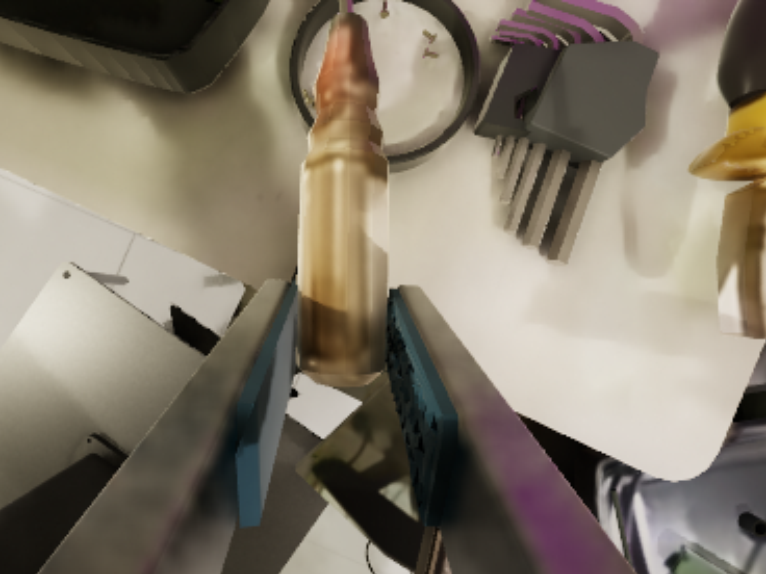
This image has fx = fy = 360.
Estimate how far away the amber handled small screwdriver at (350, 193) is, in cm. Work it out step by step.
Real span: about 2.1 cm
Edges: (300, 192), (388, 194)
Span in the image = sqrt((388 - 300)^2 + (194 - 192)^2) = 88 px
Distance = focal length * real span / span in the image = 360 * 2.1 / 88 = 8.6 cm
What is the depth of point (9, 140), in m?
0.176
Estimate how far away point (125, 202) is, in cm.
17.5
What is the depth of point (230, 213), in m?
0.175
